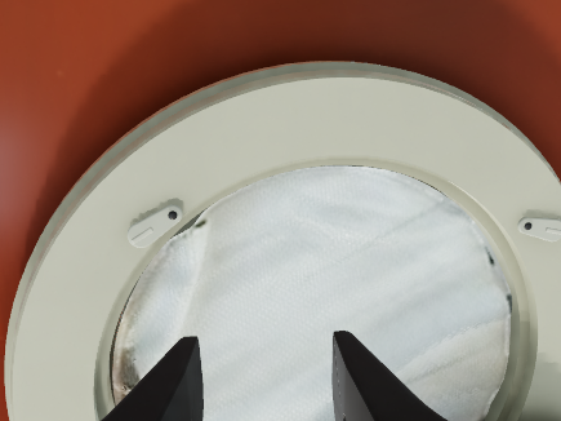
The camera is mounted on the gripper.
[INFO] sensor-to-point at (307, 207) distance: 8.9 inches
[INFO] camera-to-point at (128, 381) distance: 9.0 inches
[INFO] closer: the point at (516, 143) or the point at (374, 395): The point at (374, 395)
[INFO] the point at (241, 215) z-depth: 8.6 inches
[INFO] depth reading for the point at (226, 262): 8.9 inches
[INFO] camera range to the point at (70, 202): 8.0 inches
